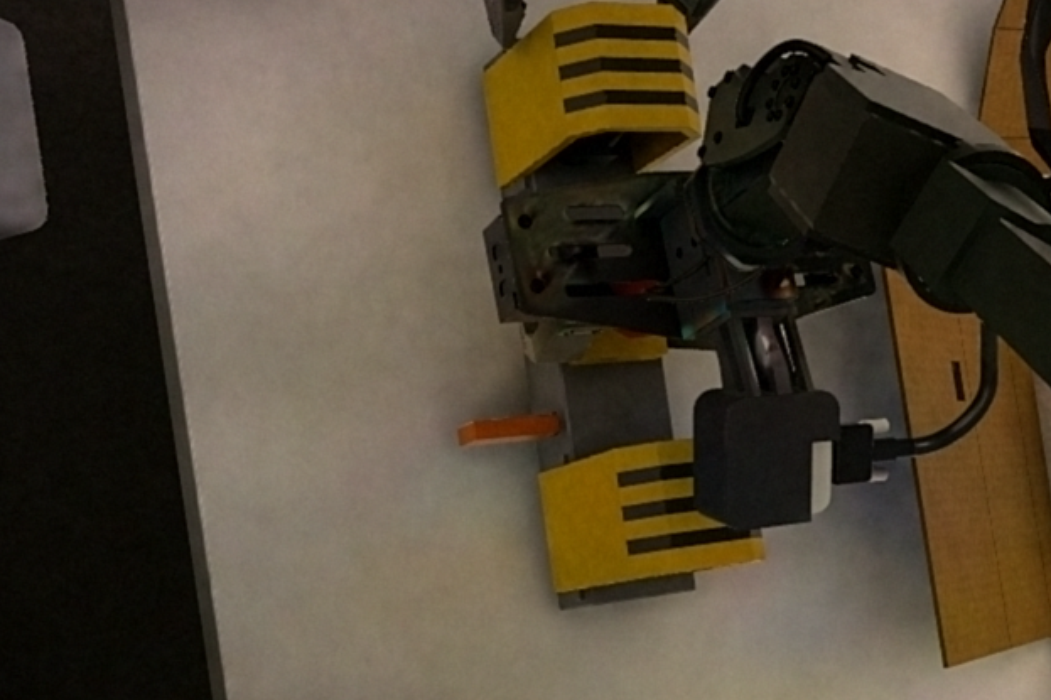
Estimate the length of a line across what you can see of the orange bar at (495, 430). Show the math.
Physical size ≈ 4.2 cm
Edges: (457, 434), (559, 425)
Size in pixels = sqrt((559 - 457)^2 + (434 - 425)^2) = 102 px
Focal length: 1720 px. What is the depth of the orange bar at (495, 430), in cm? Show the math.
Distance from the camera = focal length * physical size / size in pixels = 1720 * 4.2 / 102 = 70.8 cm
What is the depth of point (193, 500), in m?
0.67
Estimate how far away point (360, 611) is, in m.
0.69
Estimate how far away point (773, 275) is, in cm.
60.5
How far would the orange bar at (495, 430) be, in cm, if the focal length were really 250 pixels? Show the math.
Distance from the camera = focal length * physical size / size in pixels = 250 * 4.2 / 102 = 10.3 cm
